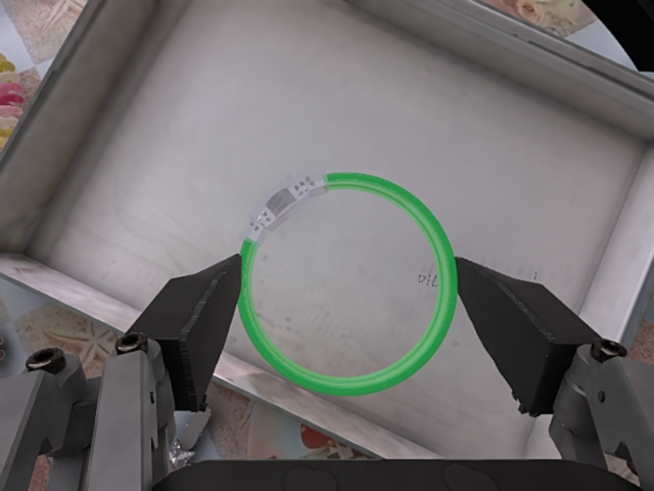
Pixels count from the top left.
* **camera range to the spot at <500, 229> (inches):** 7.7
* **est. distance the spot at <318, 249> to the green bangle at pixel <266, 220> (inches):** 2.9
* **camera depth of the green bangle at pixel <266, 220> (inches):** 4.9
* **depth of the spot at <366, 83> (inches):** 8.0
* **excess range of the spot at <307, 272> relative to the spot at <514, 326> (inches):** 4.2
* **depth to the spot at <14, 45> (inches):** 8.2
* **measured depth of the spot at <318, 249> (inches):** 7.6
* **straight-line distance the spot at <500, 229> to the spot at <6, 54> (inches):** 12.0
